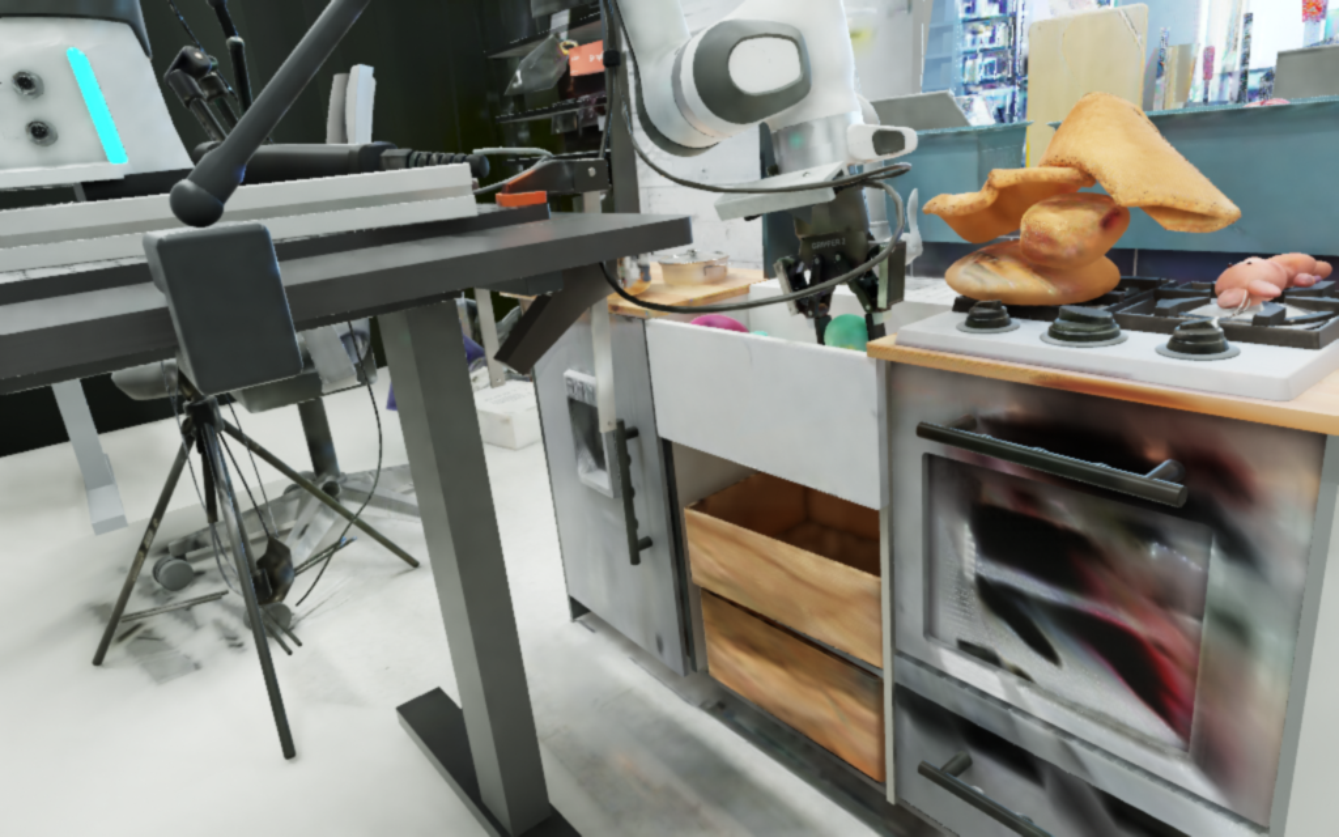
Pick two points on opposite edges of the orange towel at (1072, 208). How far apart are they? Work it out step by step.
True size ≈ 12.1 cm
Edge pixels: (1043, 155), (1115, 286)
Apparent size = sqrt((1115 - 1043)^2 + (286 - 155)^2) = 149 px
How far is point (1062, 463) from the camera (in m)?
0.611
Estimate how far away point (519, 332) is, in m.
0.746
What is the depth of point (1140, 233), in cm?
78.2
